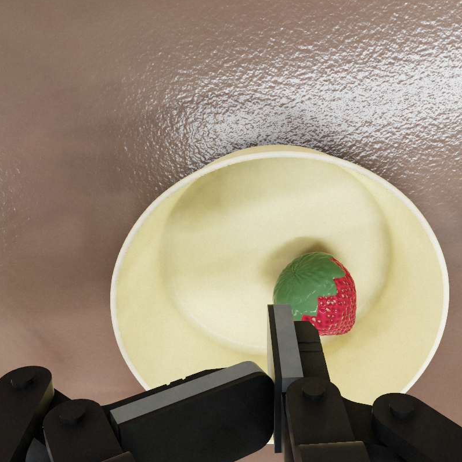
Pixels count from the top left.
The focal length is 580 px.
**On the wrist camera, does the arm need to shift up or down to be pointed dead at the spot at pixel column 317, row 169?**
Up

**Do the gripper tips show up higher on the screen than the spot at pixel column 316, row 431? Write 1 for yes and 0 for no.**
1

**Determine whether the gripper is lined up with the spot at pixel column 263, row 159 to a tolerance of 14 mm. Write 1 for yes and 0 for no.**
0

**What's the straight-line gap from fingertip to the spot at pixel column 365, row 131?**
Approximately 100 mm

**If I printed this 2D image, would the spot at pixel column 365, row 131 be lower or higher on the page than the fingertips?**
Higher

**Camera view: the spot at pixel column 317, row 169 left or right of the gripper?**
Right

